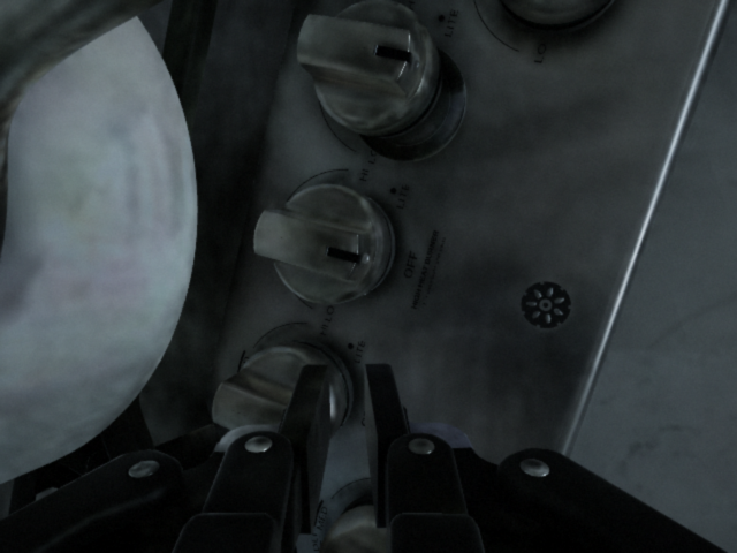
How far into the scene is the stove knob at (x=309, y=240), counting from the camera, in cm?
That's 16.4 centimeters.
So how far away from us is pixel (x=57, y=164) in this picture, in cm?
About 11.8 centimeters.
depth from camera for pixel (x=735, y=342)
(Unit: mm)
It's 169 millimeters away.
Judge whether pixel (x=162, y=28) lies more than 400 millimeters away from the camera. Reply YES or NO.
NO
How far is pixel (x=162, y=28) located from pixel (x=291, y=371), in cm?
About 20.2 centimeters, straight-line.
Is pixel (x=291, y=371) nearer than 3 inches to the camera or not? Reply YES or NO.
NO
